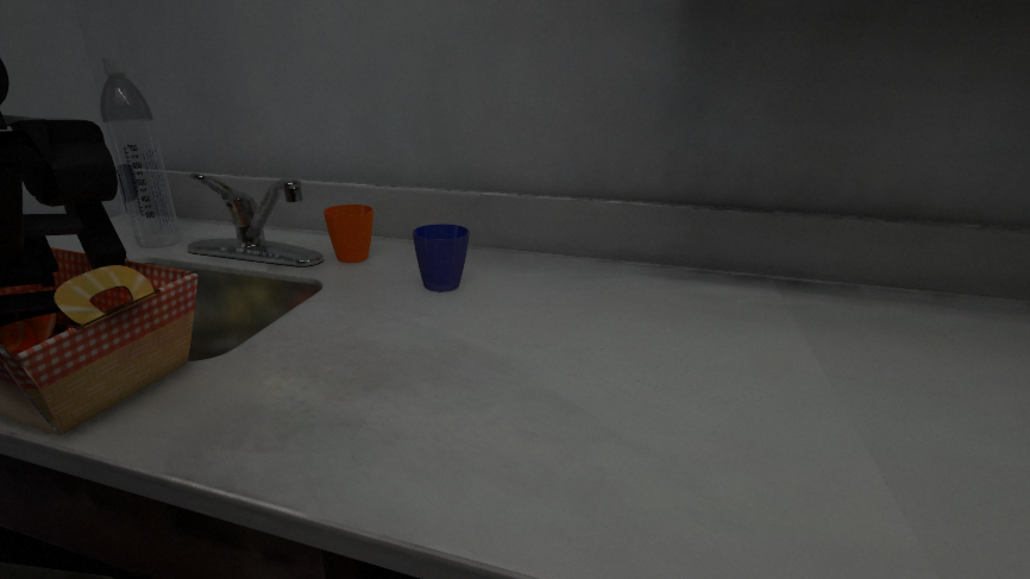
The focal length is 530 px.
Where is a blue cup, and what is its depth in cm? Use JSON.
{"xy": [434, 262], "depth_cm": 71.1}
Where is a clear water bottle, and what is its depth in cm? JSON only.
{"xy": [154, 189], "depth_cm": 88.6}
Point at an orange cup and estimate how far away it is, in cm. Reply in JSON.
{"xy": [351, 243], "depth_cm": 82.7}
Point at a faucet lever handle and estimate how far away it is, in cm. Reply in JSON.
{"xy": [237, 205], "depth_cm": 81.6}
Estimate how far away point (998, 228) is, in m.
0.675
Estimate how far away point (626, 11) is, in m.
0.716
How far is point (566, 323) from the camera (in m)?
0.648
